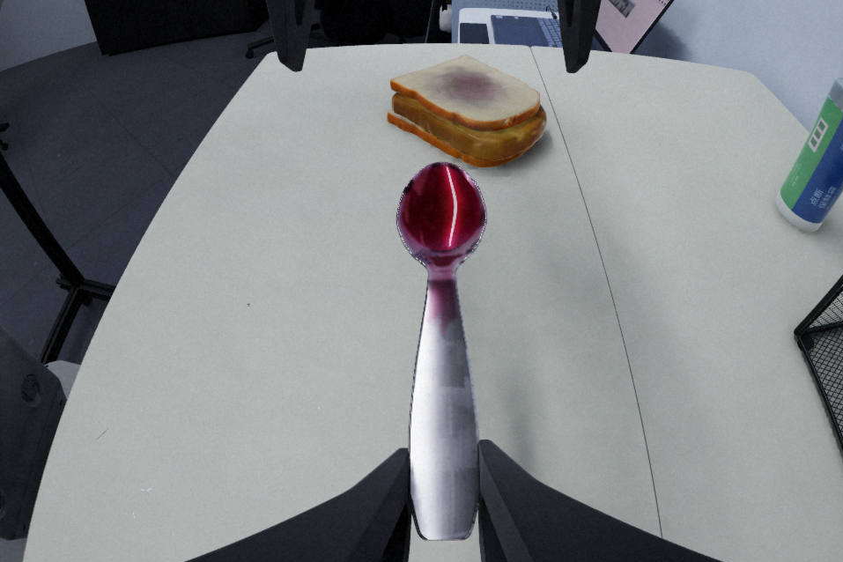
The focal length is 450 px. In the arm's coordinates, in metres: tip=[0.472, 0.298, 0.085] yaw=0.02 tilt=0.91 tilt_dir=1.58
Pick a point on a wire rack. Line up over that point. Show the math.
Wire rack: at (805, 335)
Where the gripper would land: (446, 526)
Gap right in the picture ≈ 0.282 m
Gap up in the picture ≈ 0.099 m
Picture right, in the arm's axes = (cos(yaw), sin(yaw)) = (cos(0.02), sin(0.02)) = (1.000, 0.020)
Picture up, in the arm's axes = (-sin(yaw), cos(yaw)) = (-0.020, 1.000)
Move = gap right · picture right + gap up · picture up = 0.282 · (1.000, 0.020) + 0.099 · (-0.020, 1.000) = (0.280, 0.105) m
Target = tip + move = (0.472, 0.298) + (0.280, 0.105) = (0.752, 0.403) m
Length of the move = √(0.280² + 0.105²) = 0.299 m
Lined up already (within 0.02 m)? 0.299 ≥ 0.02, so no
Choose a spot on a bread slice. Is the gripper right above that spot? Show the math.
Bread slice: at (494, 101)
Where the gripper would land: (446, 526)
Gap right in the picture ≈ 0.045 m
Gap up in the picture ≈ 0.355 m
Picture right, in the arm's axes = (cos(yaw), sin(yaw)) = (cos(0.02), sin(0.02)) = (1.000, 0.020)
Picture up, in the arm's axes = (-sin(yaw), cos(yaw)) = (-0.020, 1.000)
Move = gap right · picture right + gap up · picture up = 0.045 · (1.000, 0.020) + 0.355 · (-0.020, 1.000) = (0.038, 0.356) m
Target = tip + move = (0.472, 0.298) + (0.038, 0.356) = (0.510, 0.654) m
Length of the move = √(0.038² + 0.356²) = 0.358 m
Lined up (within 0.02 m)? 0.358 ≥ 0.02, so no
